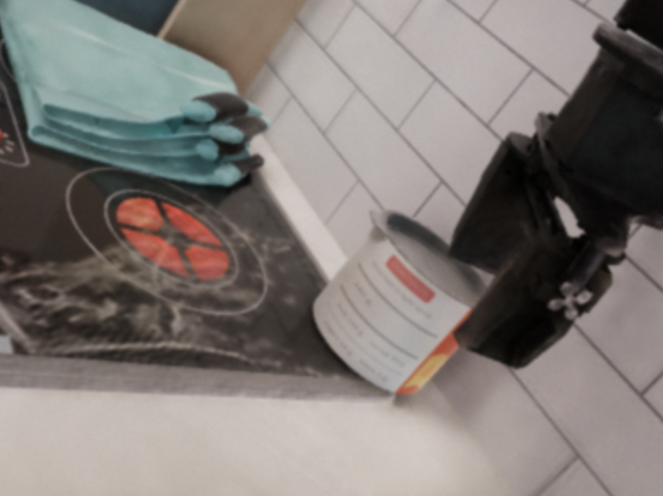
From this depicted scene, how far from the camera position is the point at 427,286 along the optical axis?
28.4 centimetres

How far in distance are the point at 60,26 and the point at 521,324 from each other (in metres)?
0.283

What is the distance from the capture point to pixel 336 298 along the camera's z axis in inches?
12.15

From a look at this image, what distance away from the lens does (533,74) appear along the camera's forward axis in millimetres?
344

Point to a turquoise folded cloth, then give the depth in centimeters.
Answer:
[185,112], 33.5 centimeters

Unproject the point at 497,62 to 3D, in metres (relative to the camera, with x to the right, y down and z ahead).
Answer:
(0.088, -0.098, 0.361)

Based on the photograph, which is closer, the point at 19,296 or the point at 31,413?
the point at 31,413

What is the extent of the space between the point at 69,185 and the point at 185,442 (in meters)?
0.121

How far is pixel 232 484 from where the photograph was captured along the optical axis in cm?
21.8

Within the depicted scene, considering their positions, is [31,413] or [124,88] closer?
[31,413]

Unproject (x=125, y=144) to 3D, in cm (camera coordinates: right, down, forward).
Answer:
(-9.4, -4.8, 32.9)

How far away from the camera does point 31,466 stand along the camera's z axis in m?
0.183

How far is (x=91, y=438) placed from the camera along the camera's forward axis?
20.1cm

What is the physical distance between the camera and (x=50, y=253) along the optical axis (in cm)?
24.5

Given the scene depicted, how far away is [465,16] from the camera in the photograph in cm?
38.3

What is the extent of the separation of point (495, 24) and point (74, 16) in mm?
235

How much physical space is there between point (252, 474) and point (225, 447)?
0.012 metres

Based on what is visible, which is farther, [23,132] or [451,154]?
[451,154]
